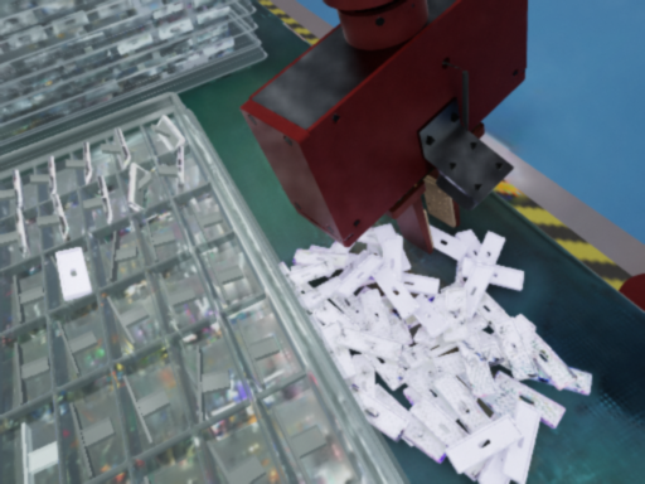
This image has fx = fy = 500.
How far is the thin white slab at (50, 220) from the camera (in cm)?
26.8
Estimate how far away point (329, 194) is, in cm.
21.9
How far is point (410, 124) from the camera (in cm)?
23.1
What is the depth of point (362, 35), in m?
0.21
